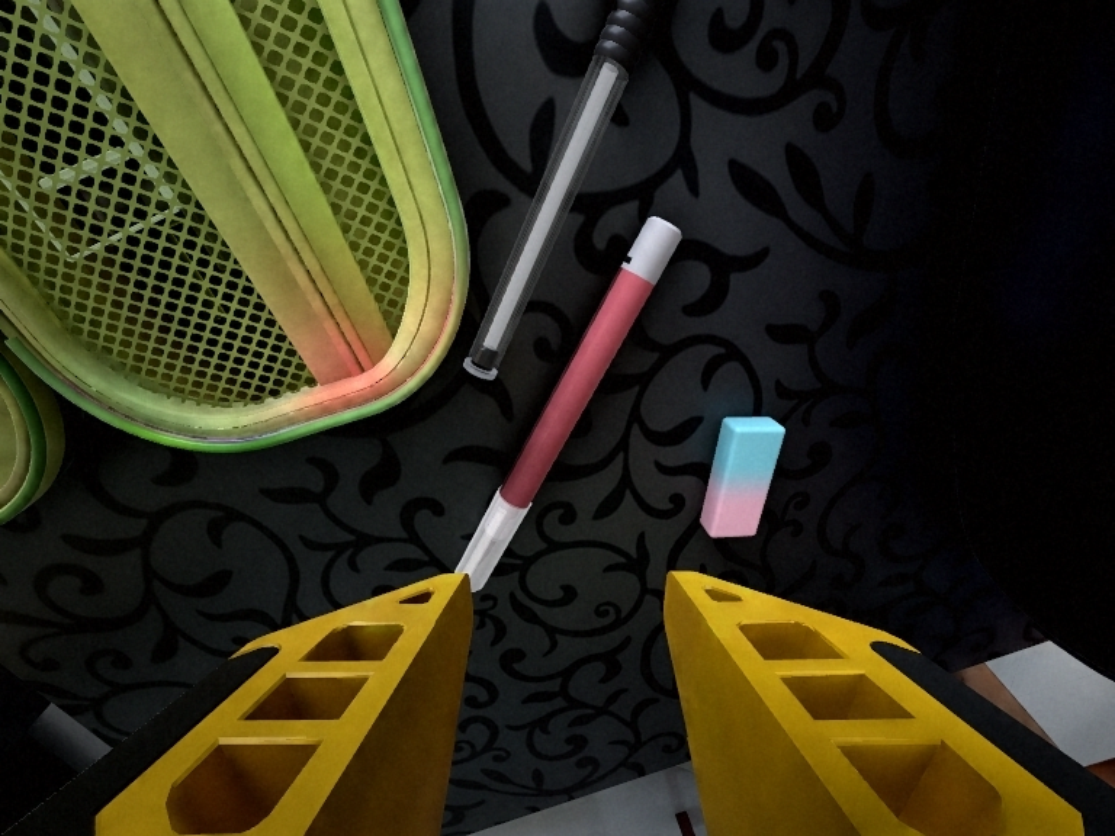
(1) what's the real distance the pink blue eraser at pixel 723,502 to the clear pen at pixel 494,331
Solution: around 10.5 centimeters
(2) How long is the pink blue eraser at its longest point?
Solution: around 4.8 centimeters
(3) Of the pink blue eraser and the pink pen at pixel 594,353, which has the smaller depth?
Solution: the pink pen
